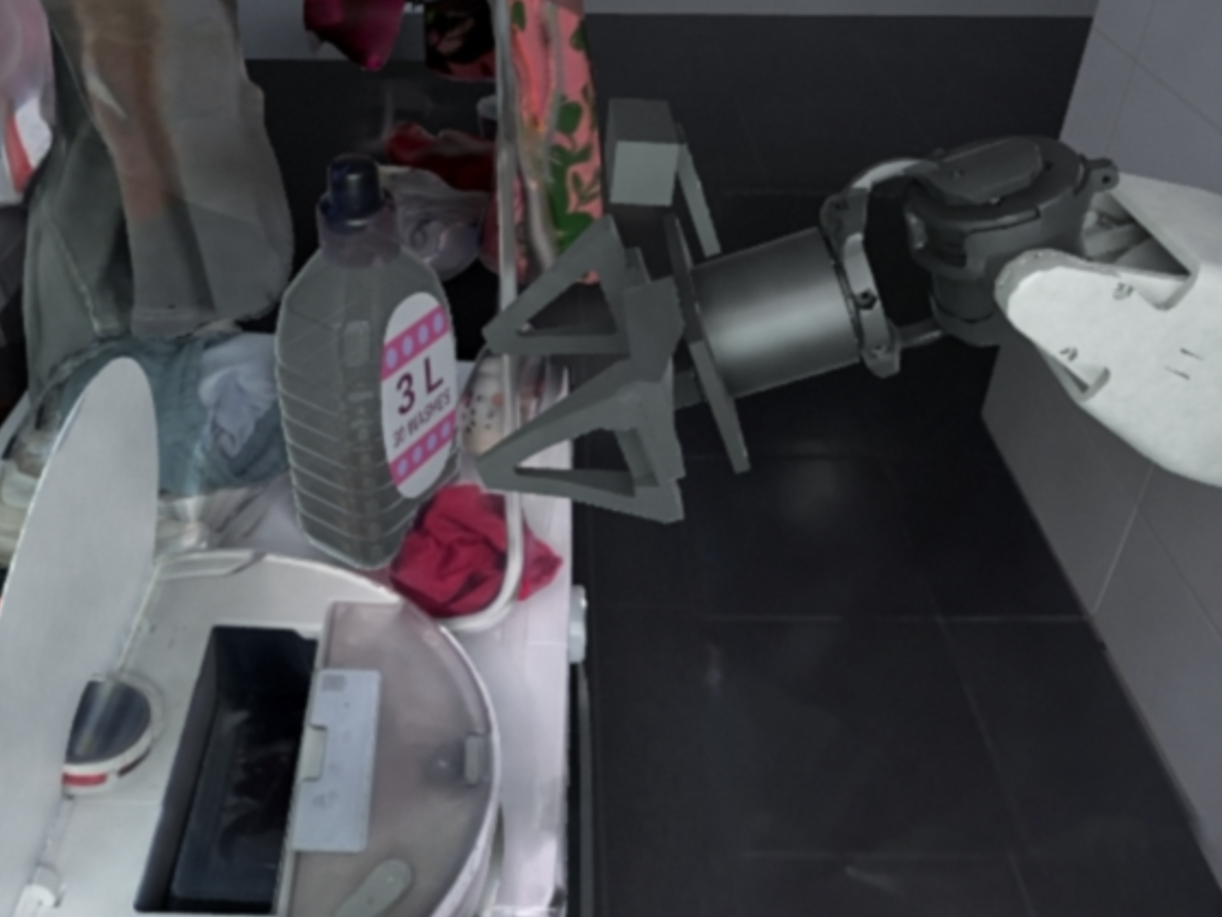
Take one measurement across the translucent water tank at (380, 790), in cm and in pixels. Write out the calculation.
True size ≈ 11.2 cm
Endpoints: (299, 778), (490, 808)
Size in pixels = sqrt((490 - 299)^2 + (808 - 778)^2) = 193 px
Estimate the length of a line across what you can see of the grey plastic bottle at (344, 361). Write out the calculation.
True size ≈ 13.8 cm
Endpoints: (274, 367), (455, 353)
Size in pixels = sqrt((455 - 274)^2 + (367 - 353)^2) = 182 px
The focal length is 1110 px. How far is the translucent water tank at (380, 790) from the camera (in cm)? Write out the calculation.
Distance = focal length * true size / size in pixels = 1110 * 11.2 / 193 = 64.4 cm
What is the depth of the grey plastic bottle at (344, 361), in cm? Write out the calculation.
Distance = focal length * true size / size in pixels = 1110 * 13.8 / 182 = 84.2 cm
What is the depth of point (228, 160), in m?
0.81
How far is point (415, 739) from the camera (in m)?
0.67
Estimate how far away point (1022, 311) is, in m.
0.40
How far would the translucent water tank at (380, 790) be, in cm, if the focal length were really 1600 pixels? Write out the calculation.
Distance = focal length * true size / size in pixels = 1600 * 11.2 / 193 = 92.8 cm
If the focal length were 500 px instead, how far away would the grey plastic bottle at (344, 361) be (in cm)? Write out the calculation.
Distance = focal length * true size / size in pixels = 500 * 13.8 / 182 = 37.9 cm
